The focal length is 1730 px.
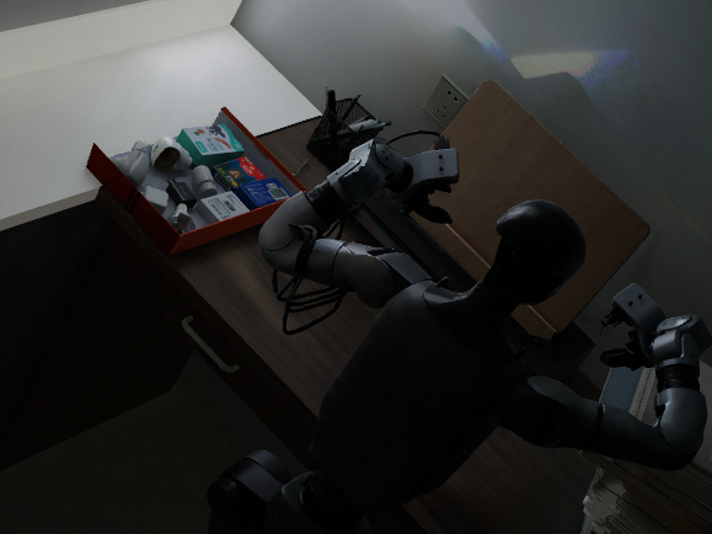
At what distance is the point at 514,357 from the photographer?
227.7cm

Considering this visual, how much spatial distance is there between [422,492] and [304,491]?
0.631 ft

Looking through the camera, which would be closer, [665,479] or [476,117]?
[665,479]

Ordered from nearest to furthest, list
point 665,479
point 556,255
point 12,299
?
point 556,255
point 665,479
point 12,299

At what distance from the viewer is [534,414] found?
2253mm

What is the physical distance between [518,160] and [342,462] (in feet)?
2.34

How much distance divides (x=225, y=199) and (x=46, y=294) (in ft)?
1.14

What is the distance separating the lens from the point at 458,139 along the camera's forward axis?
2882 mm

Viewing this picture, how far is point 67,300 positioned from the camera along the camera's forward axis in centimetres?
295.9

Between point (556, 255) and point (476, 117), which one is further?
point (476, 117)

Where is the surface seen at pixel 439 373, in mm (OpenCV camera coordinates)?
(109, 139, 2265)

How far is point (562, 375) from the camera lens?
2901mm

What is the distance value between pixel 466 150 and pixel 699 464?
0.68 metres

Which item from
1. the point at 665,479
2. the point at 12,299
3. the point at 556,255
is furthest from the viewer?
the point at 12,299

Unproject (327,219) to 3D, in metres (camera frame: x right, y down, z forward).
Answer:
(-0.040, -0.067, 2.468)

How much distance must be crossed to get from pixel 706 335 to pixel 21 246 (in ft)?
3.45

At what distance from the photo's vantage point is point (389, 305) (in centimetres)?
231.4

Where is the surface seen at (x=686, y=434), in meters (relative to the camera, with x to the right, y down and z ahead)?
(0.436, 0.221, 2.283)

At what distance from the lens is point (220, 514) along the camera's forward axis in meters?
2.54

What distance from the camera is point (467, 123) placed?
2.87m

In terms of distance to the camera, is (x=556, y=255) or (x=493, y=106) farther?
(x=493, y=106)

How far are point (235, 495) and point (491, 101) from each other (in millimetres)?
805

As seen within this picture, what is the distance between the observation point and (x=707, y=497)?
8.274ft
